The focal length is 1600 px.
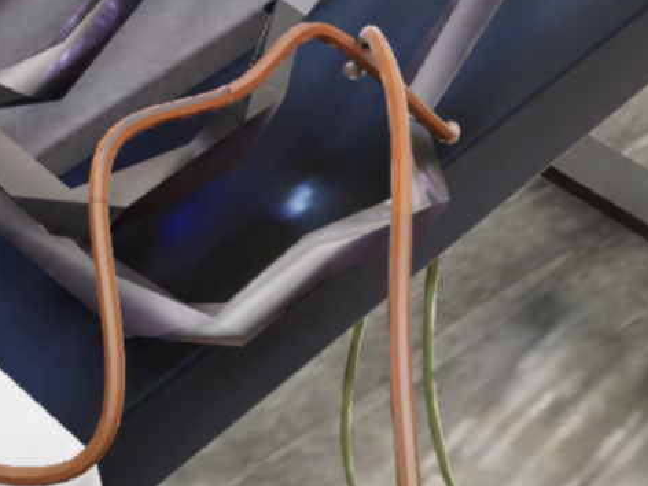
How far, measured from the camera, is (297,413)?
1467 millimetres

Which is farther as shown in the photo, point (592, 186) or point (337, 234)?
point (592, 186)

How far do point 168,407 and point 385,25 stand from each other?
12.6 centimetres

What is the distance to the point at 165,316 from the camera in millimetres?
325

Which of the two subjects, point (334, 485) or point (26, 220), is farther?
point (334, 485)

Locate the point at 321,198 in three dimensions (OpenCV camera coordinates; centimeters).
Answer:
(0.0, -1.1, 38.0)

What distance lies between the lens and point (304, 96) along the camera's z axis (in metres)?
0.40

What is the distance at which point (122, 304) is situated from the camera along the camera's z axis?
329 mm

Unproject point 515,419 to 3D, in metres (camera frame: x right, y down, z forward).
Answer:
(0.174, 0.160, 1.453)

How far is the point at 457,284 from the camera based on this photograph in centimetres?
156.0

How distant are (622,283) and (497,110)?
1182 mm

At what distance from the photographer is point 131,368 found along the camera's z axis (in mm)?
347

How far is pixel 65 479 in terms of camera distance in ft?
0.98

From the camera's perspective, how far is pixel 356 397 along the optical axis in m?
1.48

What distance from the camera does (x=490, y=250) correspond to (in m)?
1.59

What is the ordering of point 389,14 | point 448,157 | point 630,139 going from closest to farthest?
point 448,157, point 389,14, point 630,139

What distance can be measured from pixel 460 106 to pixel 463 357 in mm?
1115

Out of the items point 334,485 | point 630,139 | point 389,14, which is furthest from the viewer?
point 630,139

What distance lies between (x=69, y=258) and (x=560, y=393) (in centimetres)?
117.4

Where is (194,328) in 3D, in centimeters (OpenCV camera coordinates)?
(-2.6, 1.7, 32.4)

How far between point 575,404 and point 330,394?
0.739 ft

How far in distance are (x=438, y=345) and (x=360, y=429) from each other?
12.0 centimetres
